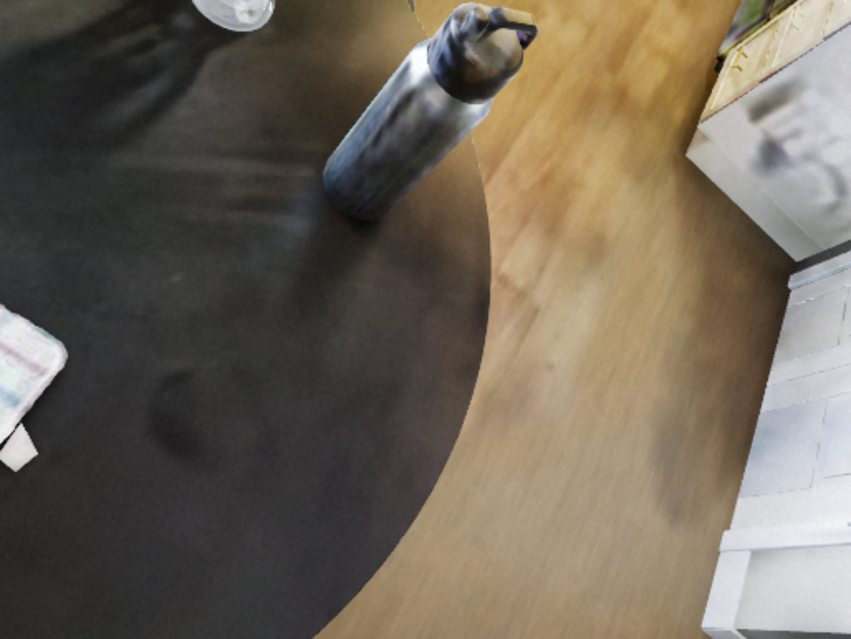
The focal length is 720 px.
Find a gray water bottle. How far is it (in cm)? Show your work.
Position in the image: (396, 121)
Endpoints: (369, 107), (432, 170)
Size in pixels = √((432 - 369)² + (170 - 107)²) = 89 px
Actual size ≈ 8.3 cm
Depth = focal length × actual size / size in pixels = 720 × 8.3 / 89 = 67.1 cm
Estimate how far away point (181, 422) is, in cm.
62.0
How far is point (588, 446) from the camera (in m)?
1.80
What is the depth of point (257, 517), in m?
0.62
